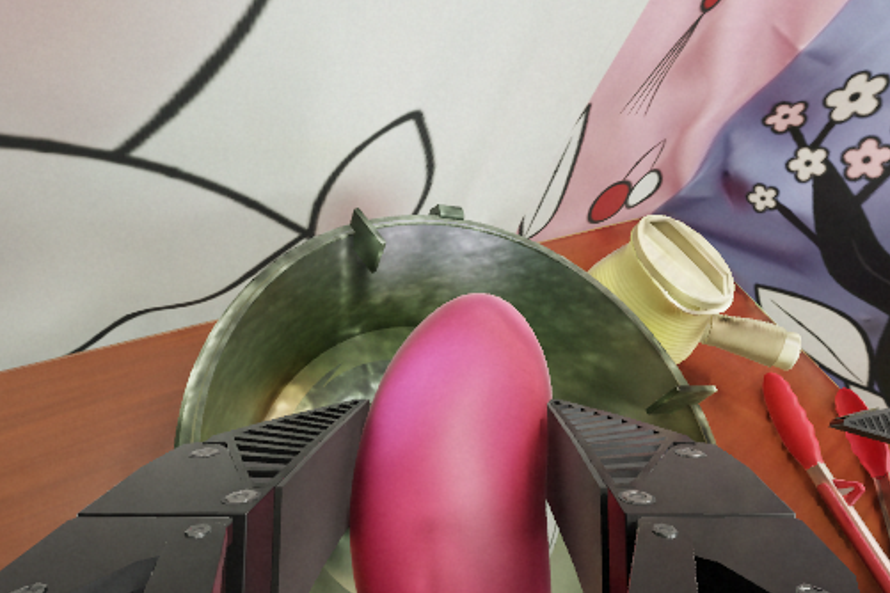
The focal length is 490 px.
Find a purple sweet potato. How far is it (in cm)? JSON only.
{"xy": [413, 565], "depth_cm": 10.1}
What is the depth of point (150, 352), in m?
0.327
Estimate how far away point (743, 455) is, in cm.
45.4
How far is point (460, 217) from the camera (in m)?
0.277
